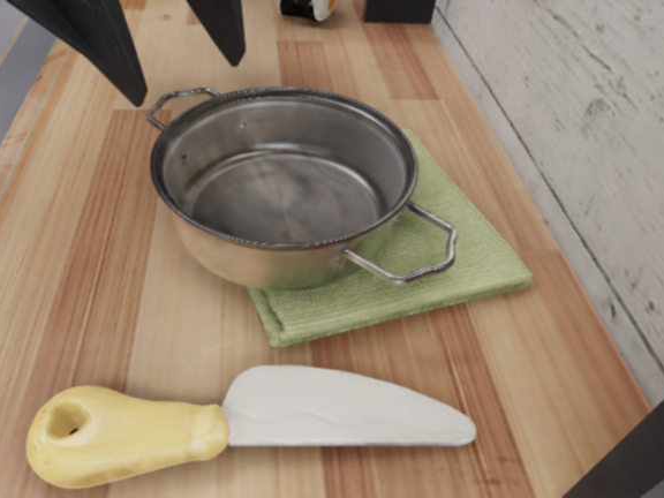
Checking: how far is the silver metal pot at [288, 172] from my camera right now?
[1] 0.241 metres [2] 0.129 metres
1
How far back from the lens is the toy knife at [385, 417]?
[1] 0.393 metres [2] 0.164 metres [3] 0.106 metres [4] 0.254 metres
2
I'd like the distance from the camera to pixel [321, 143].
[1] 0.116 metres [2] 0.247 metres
2
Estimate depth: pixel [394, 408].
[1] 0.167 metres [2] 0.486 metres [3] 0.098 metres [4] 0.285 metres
1
